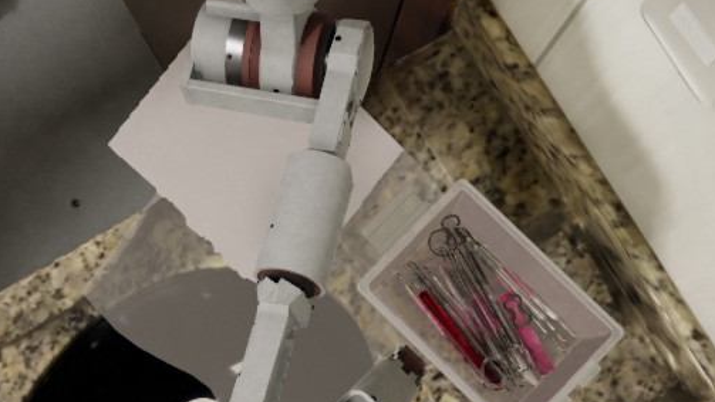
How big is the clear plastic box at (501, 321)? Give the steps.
Physical span ≈ 22.0 cm
Edge pixels: (383, 206), (572, 389)
Apparent span = √((572 − 383)² + (389 − 206)²) = 263 px
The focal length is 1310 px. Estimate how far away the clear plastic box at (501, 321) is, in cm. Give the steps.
Distance = focal length × physical span ÷ apparent span = 1310 × 22.0 ÷ 263 = 109.6 cm
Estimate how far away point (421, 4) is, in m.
1.296
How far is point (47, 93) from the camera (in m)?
1.686
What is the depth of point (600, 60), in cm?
99.5
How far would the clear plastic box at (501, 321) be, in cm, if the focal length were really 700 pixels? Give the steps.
Distance = focal length × physical span ÷ apparent span = 700 × 22.0 ÷ 263 = 58.6 cm
